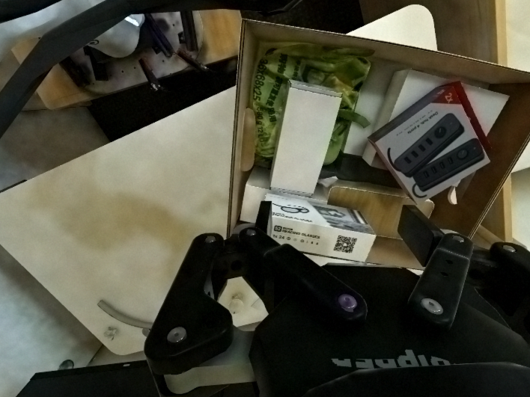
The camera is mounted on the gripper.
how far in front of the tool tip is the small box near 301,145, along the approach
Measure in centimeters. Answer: 21 centimeters
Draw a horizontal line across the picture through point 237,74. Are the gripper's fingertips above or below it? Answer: below
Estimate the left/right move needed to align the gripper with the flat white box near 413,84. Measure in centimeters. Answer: 14 centimeters right
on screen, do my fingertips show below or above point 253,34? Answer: below
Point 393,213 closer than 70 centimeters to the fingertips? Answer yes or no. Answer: yes
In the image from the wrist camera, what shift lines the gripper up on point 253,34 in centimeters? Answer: 9 centimeters left / 15 centimeters up
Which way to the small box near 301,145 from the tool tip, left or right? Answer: left
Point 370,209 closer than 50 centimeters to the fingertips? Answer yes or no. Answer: yes
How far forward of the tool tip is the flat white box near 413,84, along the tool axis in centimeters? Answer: 22 centimeters
